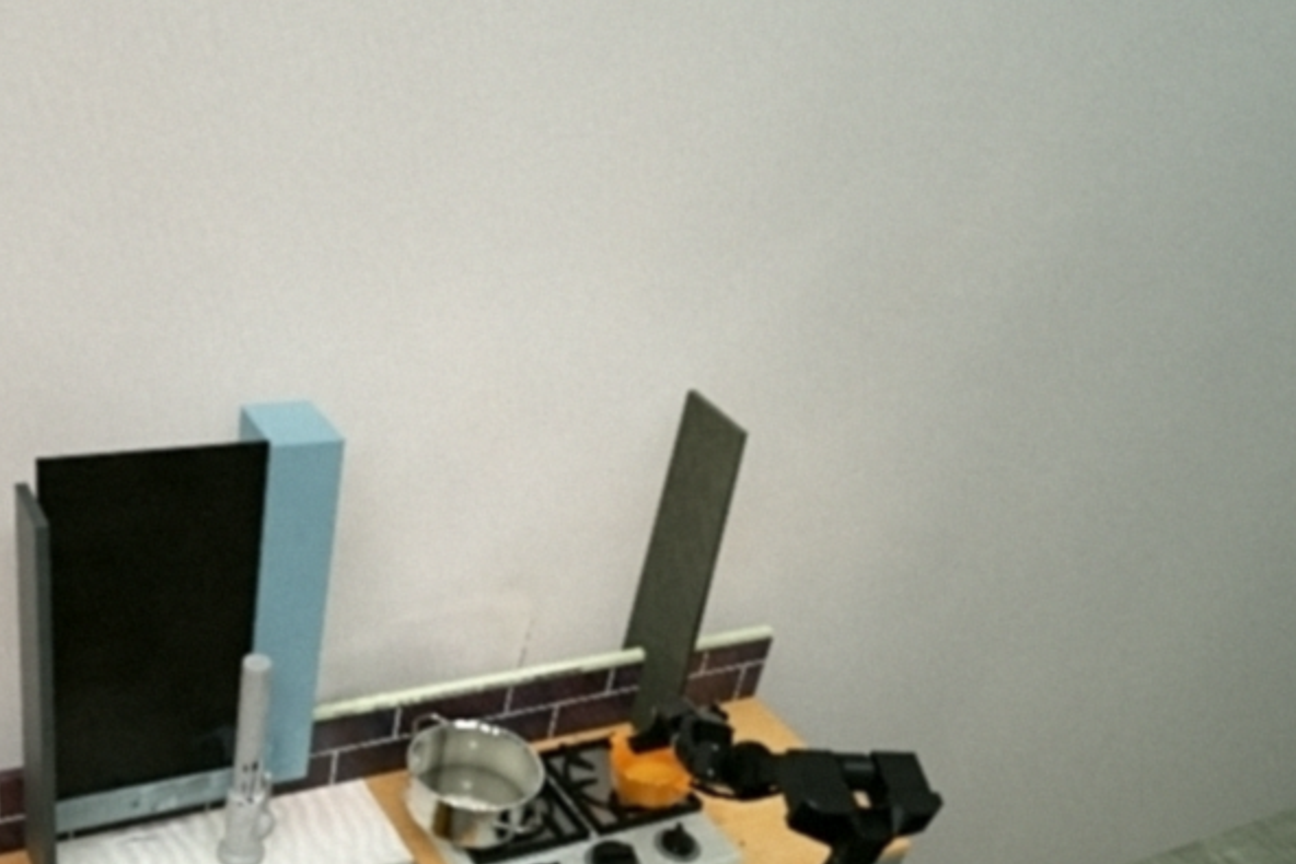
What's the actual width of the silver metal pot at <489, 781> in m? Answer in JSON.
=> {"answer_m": 0.13}
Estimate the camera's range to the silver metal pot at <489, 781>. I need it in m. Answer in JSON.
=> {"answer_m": 1.44}
